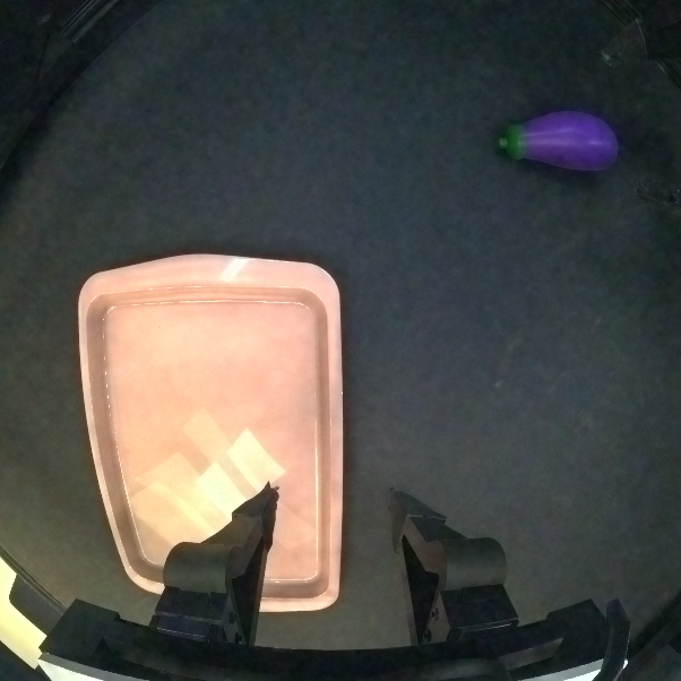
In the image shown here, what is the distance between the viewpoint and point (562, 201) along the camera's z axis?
0.187 metres

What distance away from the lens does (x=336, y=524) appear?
0.626 feet

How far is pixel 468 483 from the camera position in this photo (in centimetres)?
20.4

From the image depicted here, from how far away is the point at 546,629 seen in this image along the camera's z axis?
6.7 cm

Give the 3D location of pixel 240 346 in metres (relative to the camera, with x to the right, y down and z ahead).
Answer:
(-0.052, 0.003, 0.188)

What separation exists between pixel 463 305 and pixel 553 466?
12.6 centimetres

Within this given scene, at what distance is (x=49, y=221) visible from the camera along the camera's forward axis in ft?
0.579

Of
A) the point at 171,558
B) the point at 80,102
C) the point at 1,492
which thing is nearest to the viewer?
the point at 171,558

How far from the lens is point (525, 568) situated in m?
0.216

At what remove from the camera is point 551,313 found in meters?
0.195

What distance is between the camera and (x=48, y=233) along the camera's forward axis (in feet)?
0.582

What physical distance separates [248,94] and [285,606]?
0.316 m

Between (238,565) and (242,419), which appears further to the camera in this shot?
(242,419)

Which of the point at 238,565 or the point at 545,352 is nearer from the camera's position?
the point at 238,565

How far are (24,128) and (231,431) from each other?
22.9 centimetres

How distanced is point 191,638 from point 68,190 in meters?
0.241

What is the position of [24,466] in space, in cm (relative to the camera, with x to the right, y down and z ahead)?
(-23.4, 9.7, 19.4)
